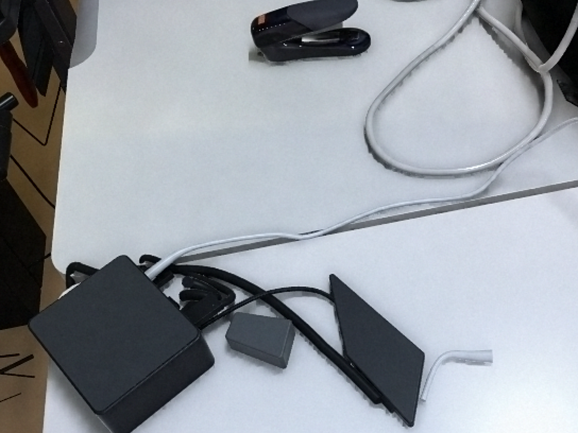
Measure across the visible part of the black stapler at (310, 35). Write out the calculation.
True span ≈ 6.2 cm
Edges: (306, 2), (313, 57)
Span in pixels = √((313 − 306)² + (57 − 2)²) = 55 px
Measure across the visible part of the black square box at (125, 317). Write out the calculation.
True span ≈ 13.4 cm
Edges: (92, 274), (182, 390)
Span in pixels = √((182 − 92)² + (390 − 274)²) = 147 px
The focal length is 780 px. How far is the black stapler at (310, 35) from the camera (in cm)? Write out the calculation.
Distance from the camera = focal length × true span ÷ span in pixels = 780 × 6.2 ÷ 55 = 87.9 cm
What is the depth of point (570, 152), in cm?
75.5
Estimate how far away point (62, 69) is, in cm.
134.3
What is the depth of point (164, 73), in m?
0.927
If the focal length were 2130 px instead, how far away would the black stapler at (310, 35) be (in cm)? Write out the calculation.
Distance from the camera = focal length × true span ÷ span in pixels = 2130 × 6.2 ÷ 55 = 240.1 cm
